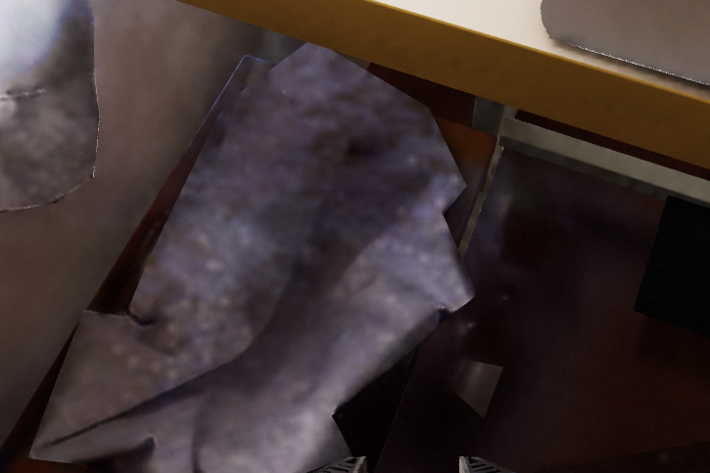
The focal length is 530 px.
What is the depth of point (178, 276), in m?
0.48
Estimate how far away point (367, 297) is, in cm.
46.8
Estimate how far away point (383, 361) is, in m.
0.46
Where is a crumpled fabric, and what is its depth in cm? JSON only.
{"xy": [191, 425], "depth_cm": 42.4}
